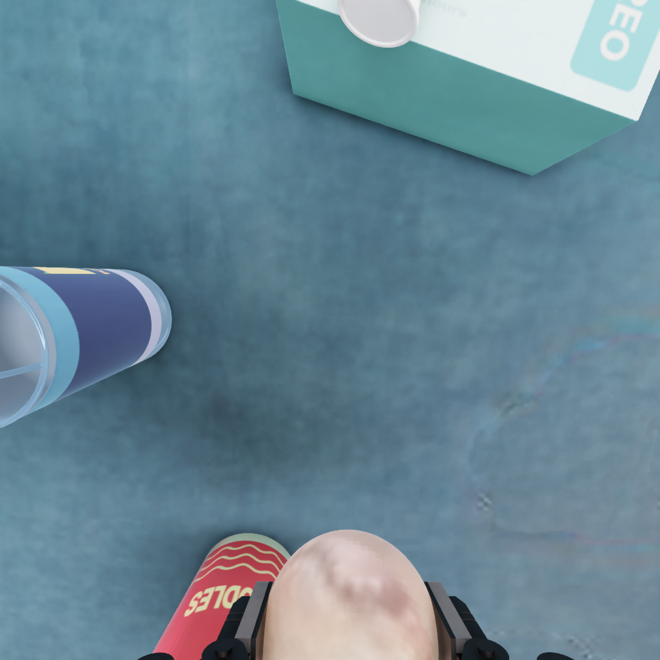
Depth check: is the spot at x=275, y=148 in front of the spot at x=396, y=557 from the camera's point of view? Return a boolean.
False
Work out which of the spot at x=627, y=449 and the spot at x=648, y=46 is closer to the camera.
The spot at x=648, y=46
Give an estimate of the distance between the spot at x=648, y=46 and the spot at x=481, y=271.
About 132 mm
